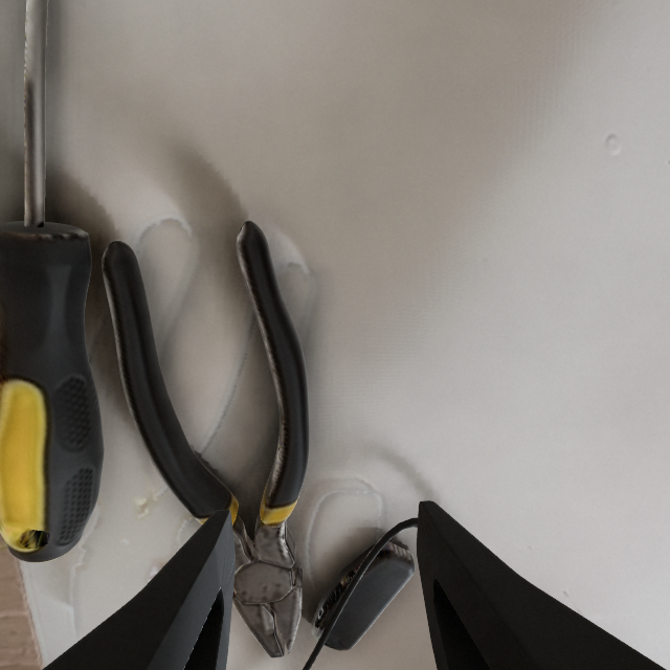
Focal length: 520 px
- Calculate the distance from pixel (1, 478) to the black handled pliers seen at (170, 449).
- 4.2 cm
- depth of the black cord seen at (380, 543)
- 16.6 cm
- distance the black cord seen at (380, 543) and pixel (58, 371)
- 10.7 cm
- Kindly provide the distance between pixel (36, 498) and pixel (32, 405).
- 2.6 cm
